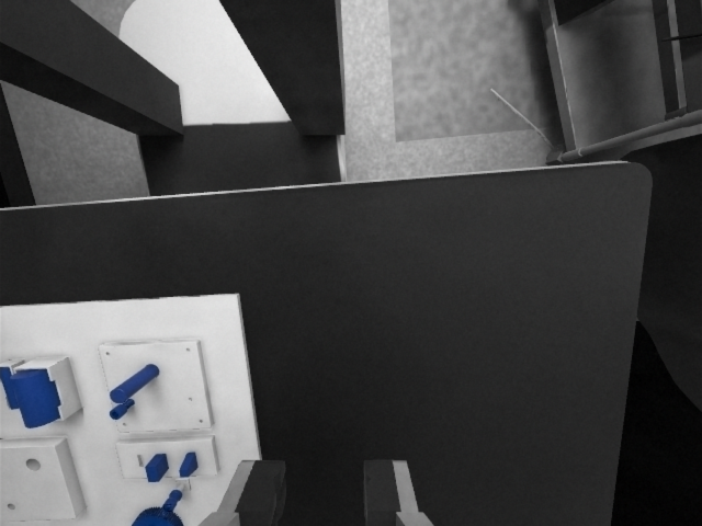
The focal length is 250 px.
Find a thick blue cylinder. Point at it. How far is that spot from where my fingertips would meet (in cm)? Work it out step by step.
Where the fingertips would meet: at (325, 470), depth ≈ 8.9 cm
Thick blue cylinder: at (34, 412), depth ≈ 26.1 cm
Ahead = object depth - fingertip depth = 26.1 - 8.9 = 17.2 cm
Right of the fingertips ≈ -32.4 cm
Down from the fingertips ≈ 8.3 cm
Straight-line distance = √(ahead² + right² + down²) = √(17.2² + (-32.4)² + 8.3²) = 37.6 cm
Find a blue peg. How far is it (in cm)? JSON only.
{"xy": [121, 391], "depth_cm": 23.7}
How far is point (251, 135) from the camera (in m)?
0.767
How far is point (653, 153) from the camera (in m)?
0.732
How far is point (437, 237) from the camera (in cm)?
26.6
